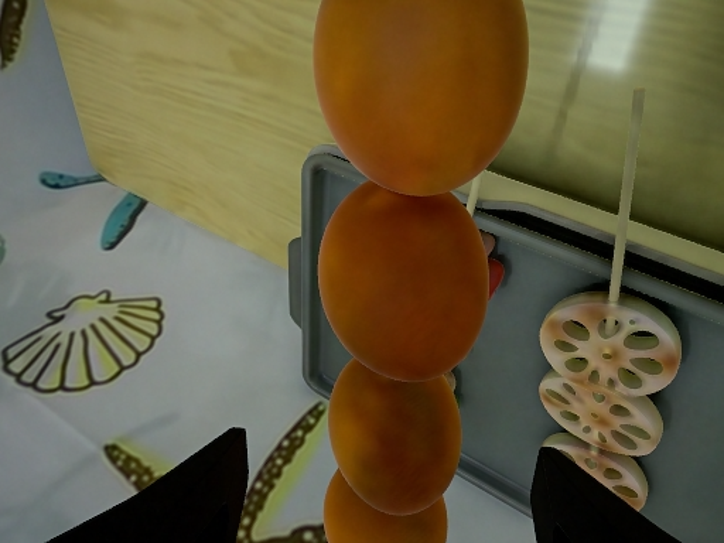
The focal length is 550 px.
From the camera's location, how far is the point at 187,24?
38.1 centimetres

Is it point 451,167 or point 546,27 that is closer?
point 451,167

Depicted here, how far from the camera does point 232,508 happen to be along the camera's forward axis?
0.105 metres

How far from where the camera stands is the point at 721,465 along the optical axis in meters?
0.255

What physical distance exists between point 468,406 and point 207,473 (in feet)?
0.860

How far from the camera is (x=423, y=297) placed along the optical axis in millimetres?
72

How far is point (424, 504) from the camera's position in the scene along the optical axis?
10.2 centimetres

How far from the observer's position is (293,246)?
0.325 m

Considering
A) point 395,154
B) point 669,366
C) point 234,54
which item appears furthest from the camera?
point 234,54

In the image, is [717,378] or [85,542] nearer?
[85,542]

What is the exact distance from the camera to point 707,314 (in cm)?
21.0

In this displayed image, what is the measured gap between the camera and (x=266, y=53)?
35.6 cm

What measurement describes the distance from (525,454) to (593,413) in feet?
0.245

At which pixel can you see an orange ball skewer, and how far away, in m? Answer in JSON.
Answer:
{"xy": [410, 96], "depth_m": 0.054}

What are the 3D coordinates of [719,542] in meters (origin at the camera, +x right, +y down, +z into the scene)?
(0.181, 0.138, 0.280)

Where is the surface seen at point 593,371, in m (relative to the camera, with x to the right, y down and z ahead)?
(0.106, 0.046, 0.253)

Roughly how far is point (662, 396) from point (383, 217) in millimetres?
233

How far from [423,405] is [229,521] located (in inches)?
1.68
